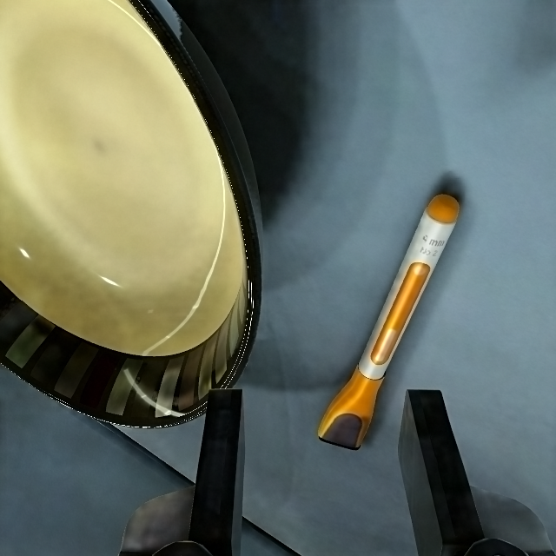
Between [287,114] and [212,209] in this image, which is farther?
[212,209]

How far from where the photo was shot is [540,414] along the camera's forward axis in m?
0.208

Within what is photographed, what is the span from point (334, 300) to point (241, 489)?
0.114 m

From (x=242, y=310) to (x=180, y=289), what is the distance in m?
0.079

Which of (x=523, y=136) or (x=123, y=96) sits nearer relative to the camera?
(x=523, y=136)

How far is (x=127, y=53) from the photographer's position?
220 millimetres

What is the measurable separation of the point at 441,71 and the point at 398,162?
0.101 feet

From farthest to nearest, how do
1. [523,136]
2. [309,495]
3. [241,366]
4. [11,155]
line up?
[309,495] > [11,155] > [241,366] > [523,136]

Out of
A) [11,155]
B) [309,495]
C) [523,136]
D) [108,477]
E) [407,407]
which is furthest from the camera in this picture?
[108,477]

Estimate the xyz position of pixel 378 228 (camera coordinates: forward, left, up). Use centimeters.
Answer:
(21.1, -3.3, 1.6)

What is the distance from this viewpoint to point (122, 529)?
35.6cm

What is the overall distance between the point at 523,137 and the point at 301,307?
4.27 inches

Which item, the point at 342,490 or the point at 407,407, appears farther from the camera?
the point at 342,490

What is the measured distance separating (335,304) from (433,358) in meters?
0.040

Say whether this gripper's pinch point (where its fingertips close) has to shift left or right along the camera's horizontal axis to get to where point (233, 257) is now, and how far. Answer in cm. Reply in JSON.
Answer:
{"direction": "left", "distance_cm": 2.6}

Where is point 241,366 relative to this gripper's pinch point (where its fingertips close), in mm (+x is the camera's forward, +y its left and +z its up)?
(54, 21, 4)

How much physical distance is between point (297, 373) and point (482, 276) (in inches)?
3.87

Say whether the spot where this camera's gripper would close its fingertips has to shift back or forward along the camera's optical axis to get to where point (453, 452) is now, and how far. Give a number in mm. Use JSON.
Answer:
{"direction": "back", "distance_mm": 22}

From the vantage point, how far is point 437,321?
0.705 ft

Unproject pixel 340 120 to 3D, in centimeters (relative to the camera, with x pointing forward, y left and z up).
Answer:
(19.9, -1.9, 4.9)

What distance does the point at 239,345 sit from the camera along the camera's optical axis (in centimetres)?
19.6

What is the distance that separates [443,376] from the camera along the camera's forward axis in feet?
0.738

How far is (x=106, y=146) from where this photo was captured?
0.249 metres

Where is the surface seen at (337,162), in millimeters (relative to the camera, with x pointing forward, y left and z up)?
(207, -19, 38)

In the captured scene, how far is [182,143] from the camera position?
22.9 centimetres

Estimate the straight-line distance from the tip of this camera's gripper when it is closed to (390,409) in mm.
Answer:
109

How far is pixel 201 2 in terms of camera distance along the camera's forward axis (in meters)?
0.205
